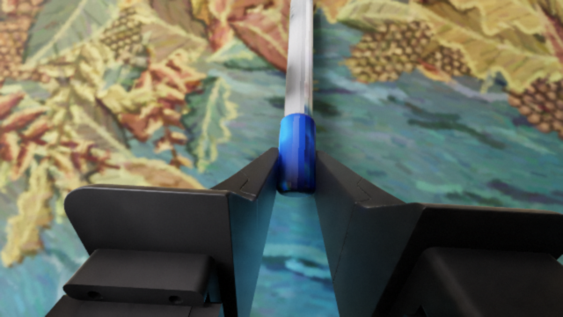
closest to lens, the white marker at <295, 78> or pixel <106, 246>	pixel <106, 246>
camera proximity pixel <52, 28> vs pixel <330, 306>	pixel <330, 306>
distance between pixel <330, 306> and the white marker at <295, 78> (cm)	12.5
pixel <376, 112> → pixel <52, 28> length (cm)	22.0
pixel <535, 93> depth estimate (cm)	14.5
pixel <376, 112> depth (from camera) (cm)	14.2
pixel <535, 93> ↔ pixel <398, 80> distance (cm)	9.1
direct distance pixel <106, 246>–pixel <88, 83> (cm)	15.0
